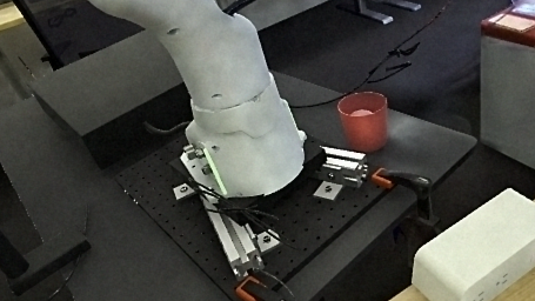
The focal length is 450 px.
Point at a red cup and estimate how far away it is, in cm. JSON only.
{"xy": [363, 138], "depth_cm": 75.9}
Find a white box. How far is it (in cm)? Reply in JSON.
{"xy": [482, 251], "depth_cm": 53.2}
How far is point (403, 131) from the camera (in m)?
0.809
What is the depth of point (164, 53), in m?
1.156
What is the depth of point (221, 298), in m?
0.598
